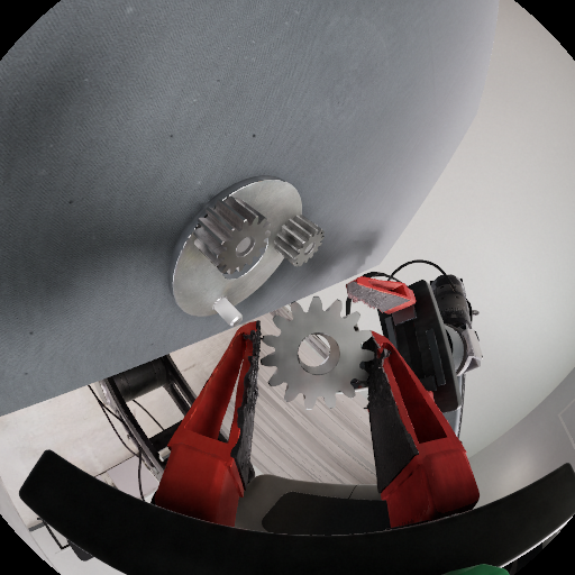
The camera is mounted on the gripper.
Now determine: the gear at [340, 341] or the point at [88, 370], which is farther from the camera? Reply in plain English.

Farther: the point at [88, 370]

The point at [391, 28] or the point at [182, 382], which one's closer? Reply in plain English.

Should be the point at [391, 28].

Let me check the distance from the point at [27, 334] to the gear at [340, 341]. In centimetres, please. No need to be exact. Reply in plain English.

17 cm

distance from the point at [391, 28] to the point at [182, 382]? In centimetres, please. No need to be exact. Reply in plain English.

About 64 cm.

i need the depth for the point at [341, 29]
In centimetres, please. No need to be exact. Reply in plain English.

10 cm from the camera.

Which of the two, the point at [299, 133] or the point at [27, 334], is further from the camera? Reply in plain English.

I think the point at [299, 133].

What's the depth of the point at [152, 312] in this frame? In centimetres, please. No need to be exact. Reply in plain English.

Roughly 17 cm.

Using depth, how far is the point at [299, 133] from the point at [341, 29]? In centimetres, please. No need to be exact. Reply in plain English.

I'd say 9 cm.

